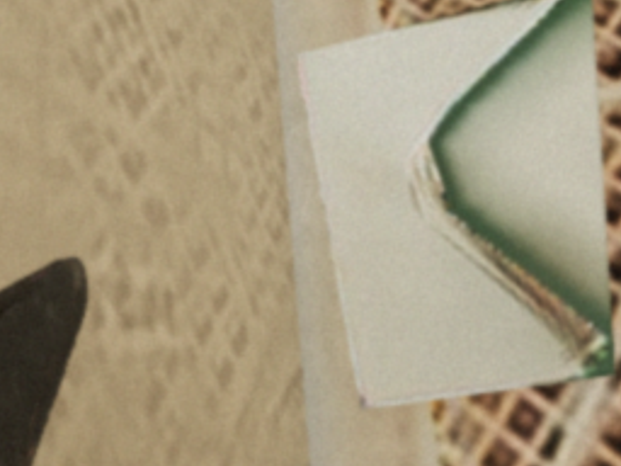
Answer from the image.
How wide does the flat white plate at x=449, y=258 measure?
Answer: 8.7 cm
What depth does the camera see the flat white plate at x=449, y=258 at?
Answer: 27.3 cm
